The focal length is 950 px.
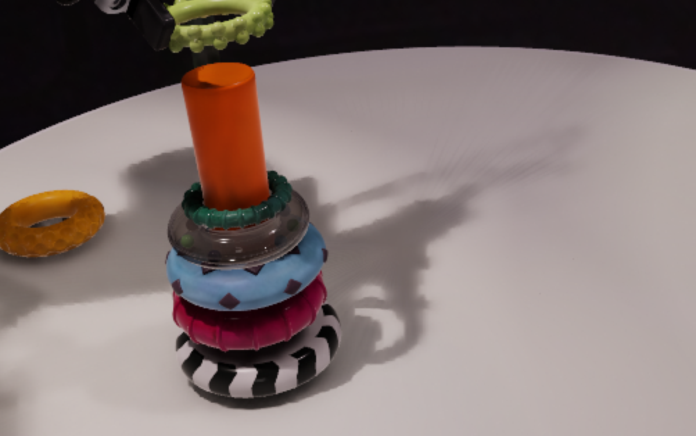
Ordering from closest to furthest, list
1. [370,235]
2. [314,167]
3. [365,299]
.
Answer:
[365,299], [370,235], [314,167]

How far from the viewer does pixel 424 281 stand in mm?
675

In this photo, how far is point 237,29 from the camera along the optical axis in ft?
1.58

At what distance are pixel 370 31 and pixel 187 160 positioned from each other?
0.84 meters

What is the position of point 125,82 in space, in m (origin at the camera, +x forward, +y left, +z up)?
(1.653, 0.385, 0.234)

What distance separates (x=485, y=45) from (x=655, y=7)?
31.3 cm

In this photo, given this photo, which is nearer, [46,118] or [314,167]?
[314,167]

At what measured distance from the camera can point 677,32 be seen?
1.72 metres

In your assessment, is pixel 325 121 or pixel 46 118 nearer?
pixel 325 121

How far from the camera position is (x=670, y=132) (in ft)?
2.81

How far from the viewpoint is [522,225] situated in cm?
73.1

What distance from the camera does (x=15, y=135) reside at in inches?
66.11

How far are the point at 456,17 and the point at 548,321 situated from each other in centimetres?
112.5

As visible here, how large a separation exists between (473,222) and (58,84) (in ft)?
3.62

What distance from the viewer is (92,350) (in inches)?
25.03

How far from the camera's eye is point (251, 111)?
1.710ft

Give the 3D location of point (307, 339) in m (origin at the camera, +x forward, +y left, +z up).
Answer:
(0.582, 0.025, -0.074)
